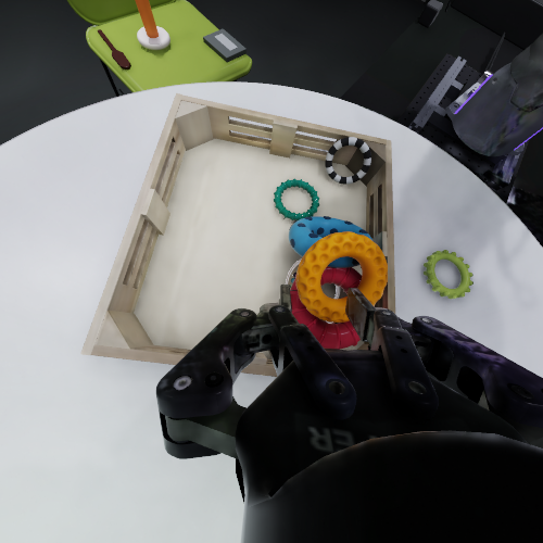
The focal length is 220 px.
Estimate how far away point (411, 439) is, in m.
0.037
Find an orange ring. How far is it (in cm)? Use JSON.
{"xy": [317, 266], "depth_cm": 19.4}
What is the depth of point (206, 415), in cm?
7.1
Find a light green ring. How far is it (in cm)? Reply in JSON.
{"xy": [431, 261], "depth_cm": 30.4}
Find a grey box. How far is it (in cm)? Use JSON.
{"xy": [222, 49], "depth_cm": 80.6}
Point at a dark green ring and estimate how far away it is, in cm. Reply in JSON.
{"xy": [276, 194], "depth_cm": 29.9}
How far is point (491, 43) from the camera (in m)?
0.725
